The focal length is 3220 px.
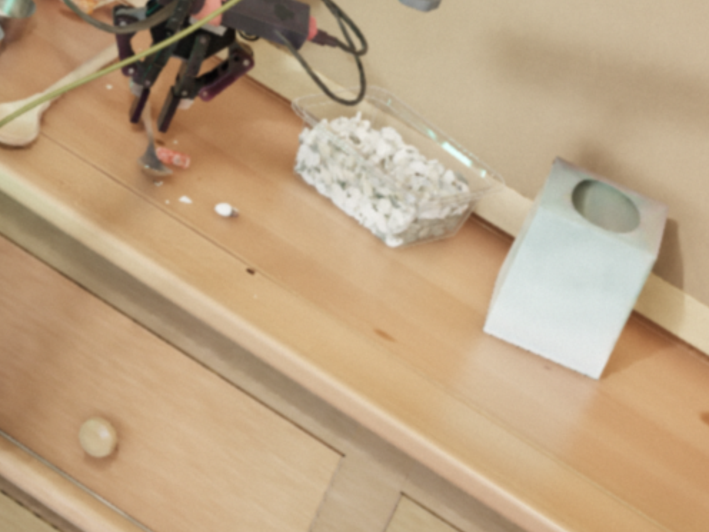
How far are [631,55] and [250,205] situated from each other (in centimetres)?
36.8

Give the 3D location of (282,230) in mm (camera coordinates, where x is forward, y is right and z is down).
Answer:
(2838, -64, -31)

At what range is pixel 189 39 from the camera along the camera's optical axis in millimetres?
2827

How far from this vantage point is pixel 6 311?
285.9cm

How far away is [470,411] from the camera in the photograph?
269.1 centimetres

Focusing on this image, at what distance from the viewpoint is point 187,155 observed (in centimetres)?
287.1

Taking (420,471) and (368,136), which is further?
(368,136)

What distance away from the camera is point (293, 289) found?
275.5cm

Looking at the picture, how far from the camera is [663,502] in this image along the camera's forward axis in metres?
2.682

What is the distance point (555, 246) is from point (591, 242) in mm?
31

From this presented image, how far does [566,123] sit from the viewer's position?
293.5 centimetres

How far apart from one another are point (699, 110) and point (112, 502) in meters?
0.630

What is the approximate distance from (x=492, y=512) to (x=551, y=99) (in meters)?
0.441

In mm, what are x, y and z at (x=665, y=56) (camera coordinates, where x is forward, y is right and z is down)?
(2878, 278, -187)

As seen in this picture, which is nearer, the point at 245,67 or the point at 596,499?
the point at 596,499

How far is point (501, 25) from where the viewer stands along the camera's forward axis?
9.658 ft

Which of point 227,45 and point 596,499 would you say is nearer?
point 596,499
